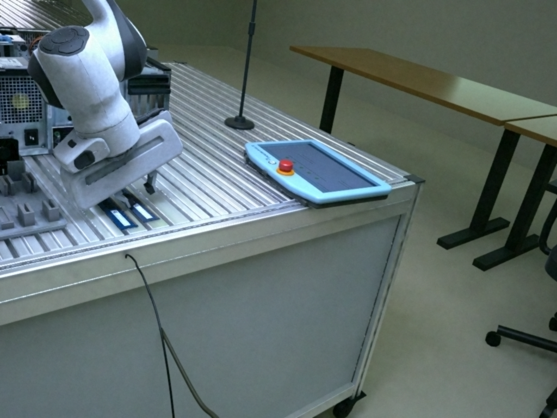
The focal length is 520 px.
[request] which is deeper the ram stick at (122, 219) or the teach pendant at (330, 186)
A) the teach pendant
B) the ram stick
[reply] A)
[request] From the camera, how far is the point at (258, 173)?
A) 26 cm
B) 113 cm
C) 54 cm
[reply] B)
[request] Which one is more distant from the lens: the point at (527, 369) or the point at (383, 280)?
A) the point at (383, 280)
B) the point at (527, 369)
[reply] B)
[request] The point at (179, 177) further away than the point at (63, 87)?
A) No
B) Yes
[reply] B)
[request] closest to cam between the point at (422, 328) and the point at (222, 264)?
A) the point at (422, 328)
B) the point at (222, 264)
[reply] B)
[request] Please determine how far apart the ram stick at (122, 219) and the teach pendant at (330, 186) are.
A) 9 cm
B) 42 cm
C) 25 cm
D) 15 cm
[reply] B)
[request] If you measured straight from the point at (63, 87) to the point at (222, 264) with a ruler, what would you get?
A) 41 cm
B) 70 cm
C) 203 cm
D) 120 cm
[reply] A)
